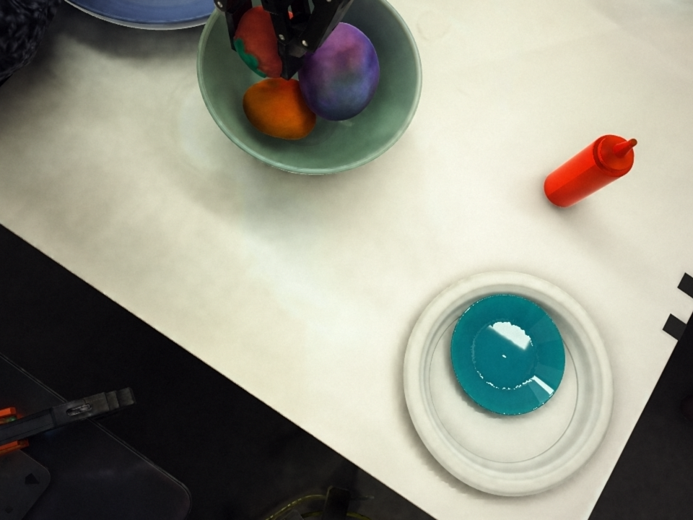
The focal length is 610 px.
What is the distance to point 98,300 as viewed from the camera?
3.985ft

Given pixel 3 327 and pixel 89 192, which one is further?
pixel 3 327

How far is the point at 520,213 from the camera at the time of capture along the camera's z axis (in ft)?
1.78

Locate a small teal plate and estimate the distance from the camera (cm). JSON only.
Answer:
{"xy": [521, 348], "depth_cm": 51.1}

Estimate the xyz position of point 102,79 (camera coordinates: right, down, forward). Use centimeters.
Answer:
(-20.8, -15.4, 51.4)

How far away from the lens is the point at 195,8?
1.751ft

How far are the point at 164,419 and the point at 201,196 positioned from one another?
807 millimetres

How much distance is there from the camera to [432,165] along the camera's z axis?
542 millimetres

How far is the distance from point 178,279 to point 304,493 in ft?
2.74

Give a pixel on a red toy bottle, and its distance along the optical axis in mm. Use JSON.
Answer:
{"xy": [564, 180], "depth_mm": 515}

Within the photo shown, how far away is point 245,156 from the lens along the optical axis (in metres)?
0.52

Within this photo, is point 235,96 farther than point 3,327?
No

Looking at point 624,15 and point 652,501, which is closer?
point 624,15

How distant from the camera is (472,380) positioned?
496 mm

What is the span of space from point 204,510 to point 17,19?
3.219ft

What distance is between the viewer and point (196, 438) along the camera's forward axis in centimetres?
118.5

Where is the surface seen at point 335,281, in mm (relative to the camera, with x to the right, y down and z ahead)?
(-9, 18, 506)

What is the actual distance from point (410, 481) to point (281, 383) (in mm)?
127

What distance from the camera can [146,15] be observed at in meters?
0.52
